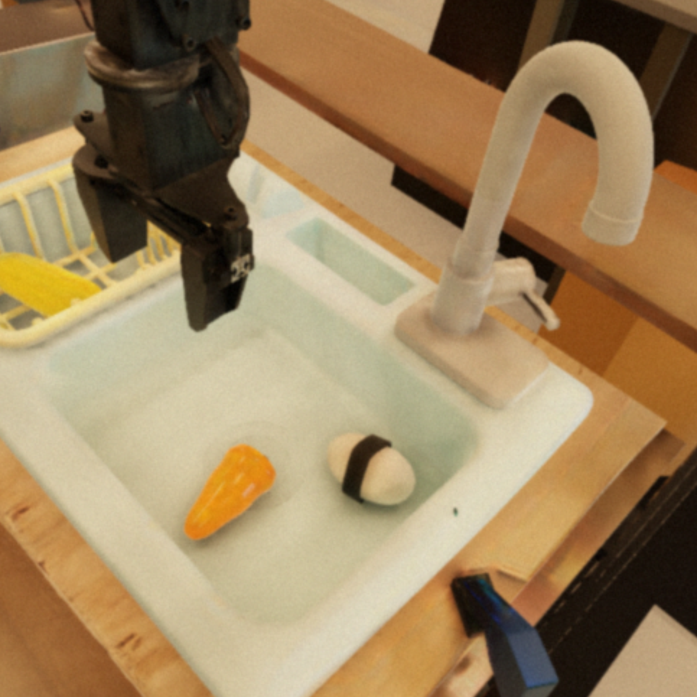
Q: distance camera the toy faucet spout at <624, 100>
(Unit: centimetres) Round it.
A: ~26 cm
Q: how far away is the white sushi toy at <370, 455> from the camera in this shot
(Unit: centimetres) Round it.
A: ~38 cm
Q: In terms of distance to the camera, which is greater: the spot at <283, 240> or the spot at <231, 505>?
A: the spot at <283, 240>
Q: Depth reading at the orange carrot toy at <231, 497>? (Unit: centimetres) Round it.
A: ~36 cm
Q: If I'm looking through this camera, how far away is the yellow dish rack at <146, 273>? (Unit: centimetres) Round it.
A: ~41 cm
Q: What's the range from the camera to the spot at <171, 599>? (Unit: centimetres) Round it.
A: ~29 cm
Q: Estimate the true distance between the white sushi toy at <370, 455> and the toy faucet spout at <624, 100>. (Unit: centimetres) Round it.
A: ~21 cm
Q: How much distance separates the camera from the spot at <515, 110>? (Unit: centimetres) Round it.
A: ~31 cm
